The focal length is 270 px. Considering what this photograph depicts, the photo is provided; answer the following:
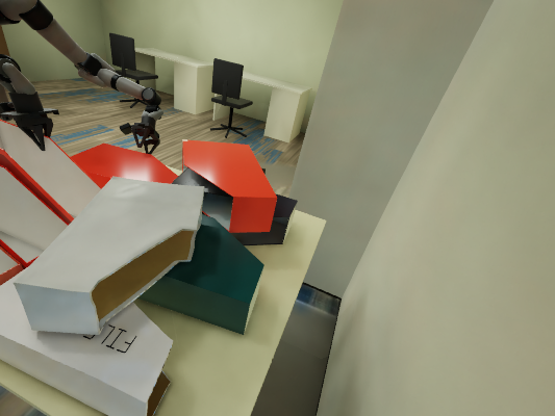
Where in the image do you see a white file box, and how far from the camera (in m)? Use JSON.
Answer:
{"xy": [106, 255], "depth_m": 0.444}

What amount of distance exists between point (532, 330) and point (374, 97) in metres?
1.09

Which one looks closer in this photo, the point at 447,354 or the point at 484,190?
the point at 447,354

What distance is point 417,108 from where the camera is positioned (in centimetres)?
118.2

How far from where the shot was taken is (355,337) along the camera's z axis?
1.05 m

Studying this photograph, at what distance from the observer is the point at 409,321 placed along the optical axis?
64.6 centimetres

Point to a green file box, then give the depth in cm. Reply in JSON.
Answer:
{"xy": [222, 264], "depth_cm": 63.7}

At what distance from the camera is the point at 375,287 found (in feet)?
3.44

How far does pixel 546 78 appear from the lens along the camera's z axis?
49.3 cm

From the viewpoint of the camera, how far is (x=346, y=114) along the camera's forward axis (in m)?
1.27

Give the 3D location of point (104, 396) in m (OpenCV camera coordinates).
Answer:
(-0.276, 0.300, 0.414)

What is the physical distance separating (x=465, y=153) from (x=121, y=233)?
0.81 meters

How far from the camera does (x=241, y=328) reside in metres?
0.61

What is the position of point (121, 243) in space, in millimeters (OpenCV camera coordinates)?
(-284, 65, 473)

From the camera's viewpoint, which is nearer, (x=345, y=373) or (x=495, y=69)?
(x=495, y=69)

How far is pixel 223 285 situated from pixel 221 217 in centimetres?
25.5

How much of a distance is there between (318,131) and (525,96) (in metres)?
0.87

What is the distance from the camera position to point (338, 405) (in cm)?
93.2

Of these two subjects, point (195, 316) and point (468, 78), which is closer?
point (195, 316)
